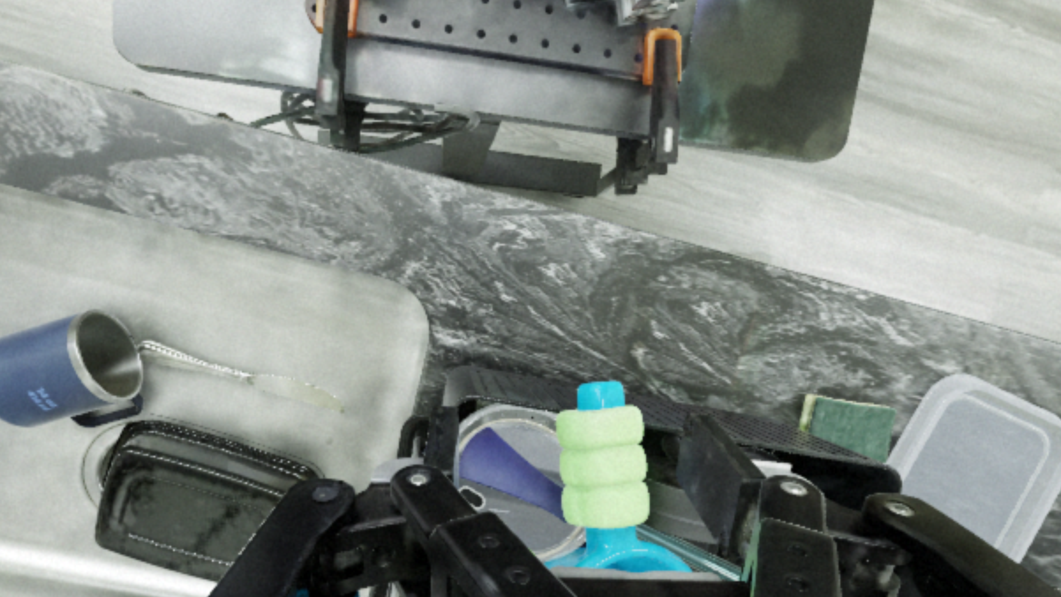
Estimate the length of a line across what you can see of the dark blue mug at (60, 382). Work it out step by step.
True size ≈ 8.9 cm
Edge pixels: (44, 323), (71, 418)
Size in the image = √((71 − 44)² + (418 − 323)²) = 99 px
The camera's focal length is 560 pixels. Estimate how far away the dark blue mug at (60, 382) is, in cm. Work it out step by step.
Depth = focal length × true size / size in the image = 560 × 8.9 / 99 = 50.3 cm
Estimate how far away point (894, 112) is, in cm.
131.6
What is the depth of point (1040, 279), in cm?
140.5
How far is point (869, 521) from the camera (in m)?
0.114
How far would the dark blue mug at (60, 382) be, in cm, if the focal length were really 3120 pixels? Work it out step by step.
Depth = focal length × true size / size in the image = 3120 × 8.9 / 99 = 280.5 cm
